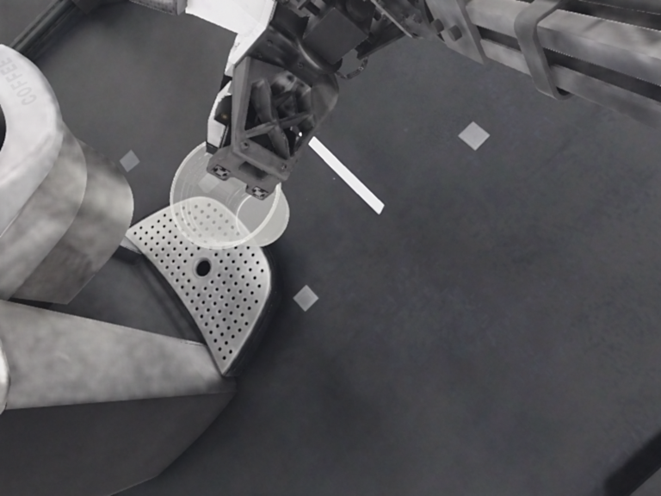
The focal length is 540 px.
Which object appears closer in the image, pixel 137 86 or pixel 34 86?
pixel 34 86

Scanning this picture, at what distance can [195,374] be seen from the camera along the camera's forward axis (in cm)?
43.8

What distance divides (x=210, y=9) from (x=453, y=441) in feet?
1.194

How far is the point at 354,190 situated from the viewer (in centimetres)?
52.1

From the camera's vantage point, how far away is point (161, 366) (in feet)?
1.289

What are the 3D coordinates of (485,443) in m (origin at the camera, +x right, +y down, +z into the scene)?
(0.125, 0.157, 0.434)

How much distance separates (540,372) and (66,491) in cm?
36.0

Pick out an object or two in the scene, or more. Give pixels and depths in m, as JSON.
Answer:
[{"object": "perforated tray", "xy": [188, 266], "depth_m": 0.517}]

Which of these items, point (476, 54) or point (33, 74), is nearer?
point (476, 54)

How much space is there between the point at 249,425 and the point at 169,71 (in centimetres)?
40.6

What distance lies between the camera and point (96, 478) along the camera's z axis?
38.7cm

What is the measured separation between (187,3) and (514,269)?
0.325 m

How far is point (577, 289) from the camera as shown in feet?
1.447

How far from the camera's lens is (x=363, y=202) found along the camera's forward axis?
0.515 m

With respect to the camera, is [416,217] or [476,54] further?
[416,217]

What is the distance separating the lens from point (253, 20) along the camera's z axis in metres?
0.315

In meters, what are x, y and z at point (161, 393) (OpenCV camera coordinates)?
(-0.118, 0.102, 0.375)

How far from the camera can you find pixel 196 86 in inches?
23.96
